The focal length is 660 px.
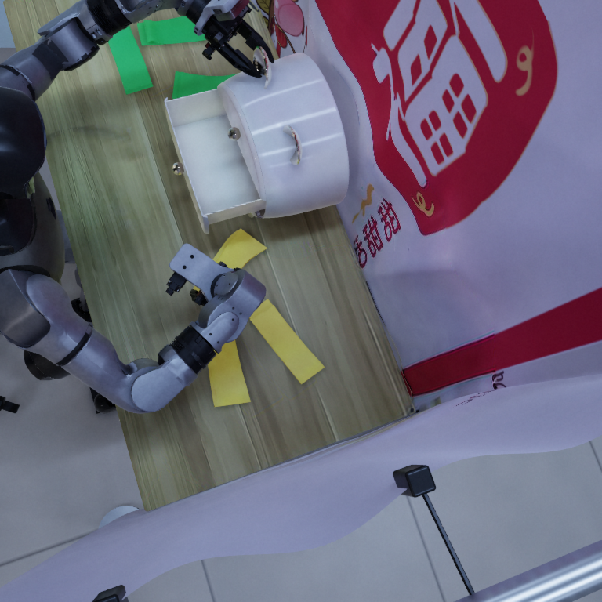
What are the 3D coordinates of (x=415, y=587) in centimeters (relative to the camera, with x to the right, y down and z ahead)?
(32.1, 80.0, 183.3)

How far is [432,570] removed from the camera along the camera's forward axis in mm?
1849

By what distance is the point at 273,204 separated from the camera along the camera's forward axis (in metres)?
1.074

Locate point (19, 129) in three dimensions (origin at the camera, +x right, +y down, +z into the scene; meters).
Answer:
(-0.293, -0.178, 0.681)

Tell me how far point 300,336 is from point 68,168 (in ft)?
1.727

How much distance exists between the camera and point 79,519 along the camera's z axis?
1758mm

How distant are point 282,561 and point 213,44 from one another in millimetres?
1369

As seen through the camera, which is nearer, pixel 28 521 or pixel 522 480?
pixel 28 521

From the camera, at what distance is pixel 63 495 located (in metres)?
1.766

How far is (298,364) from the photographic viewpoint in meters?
1.176

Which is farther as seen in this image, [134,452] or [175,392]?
[134,452]

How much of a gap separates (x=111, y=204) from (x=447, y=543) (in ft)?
3.317

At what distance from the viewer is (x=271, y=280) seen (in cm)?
120.9

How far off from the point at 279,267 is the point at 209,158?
0.764ft

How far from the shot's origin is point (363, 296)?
122.6 cm

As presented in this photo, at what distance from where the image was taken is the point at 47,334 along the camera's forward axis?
0.821m

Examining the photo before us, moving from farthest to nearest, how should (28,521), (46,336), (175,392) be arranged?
(28,521) > (175,392) > (46,336)
